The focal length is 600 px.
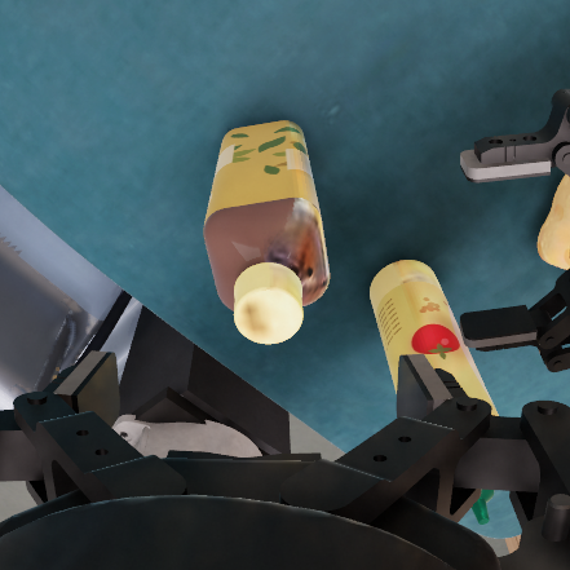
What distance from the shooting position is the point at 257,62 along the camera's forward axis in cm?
39.0

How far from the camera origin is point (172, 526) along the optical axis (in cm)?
5.3

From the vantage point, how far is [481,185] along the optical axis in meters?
0.45

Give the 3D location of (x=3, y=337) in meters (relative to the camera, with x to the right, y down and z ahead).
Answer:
(-0.280, 0.063, 0.561)

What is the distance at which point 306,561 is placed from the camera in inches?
1.99

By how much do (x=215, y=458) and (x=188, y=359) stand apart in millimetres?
488

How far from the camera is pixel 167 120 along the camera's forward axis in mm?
411

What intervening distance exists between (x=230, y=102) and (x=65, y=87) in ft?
0.40

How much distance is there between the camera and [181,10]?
0.37 metres

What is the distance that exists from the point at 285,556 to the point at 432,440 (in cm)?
6.7

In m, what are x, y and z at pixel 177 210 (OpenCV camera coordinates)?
(-0.082, -0.056, 0.451)

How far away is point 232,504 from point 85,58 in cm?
39.5

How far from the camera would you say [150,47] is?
0.38 meters

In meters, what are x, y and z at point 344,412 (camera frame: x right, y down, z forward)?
(0.057, 0.125, 0.575)

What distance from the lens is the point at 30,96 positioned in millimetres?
397

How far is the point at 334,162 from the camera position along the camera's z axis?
1.419 feet

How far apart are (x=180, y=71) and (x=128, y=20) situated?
0.05 meters
